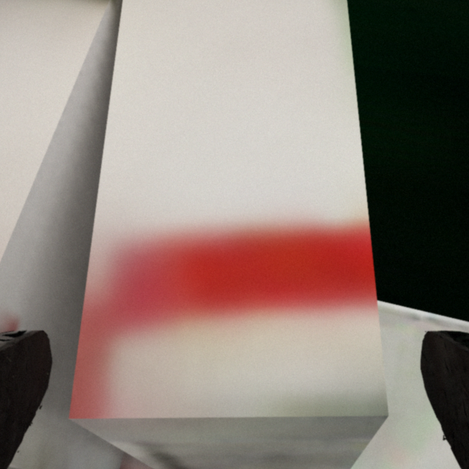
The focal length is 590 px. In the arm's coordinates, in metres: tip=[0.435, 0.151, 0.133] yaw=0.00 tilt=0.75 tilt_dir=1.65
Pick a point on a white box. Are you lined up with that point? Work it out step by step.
White box: at (209, 64)
Going straight down, the gripper lands at: (263, 436)
Gap right in the picture ≈ -0.008 m
Gap up in the picture ≈ 0.070 m
Picture right, in the arm's axes = (cos(yaw), sin(yaw)) = (cos(0.00), sin(0.00)) = (1.000, 0.000)
Picture up, in the arm's axes = (-sin(yaw), cos(yaw)) = (0.000, 1.000)
Move = gap right · picture right + gap up · picture up = -0.008 · (1.000, 0.000) + 0.070 · (0.000, 1.000) = (-0.008, 0.070) m
Goal = tip + move = (0.435, 0.151) + (-0.008, 0.070) = (0.427, 0.221) m
Distance to move = √((-0.008)² + 0.070²) = 0.070 m
Lined up (within 0.02 m)? 0.070 ≥ 0.02, so no
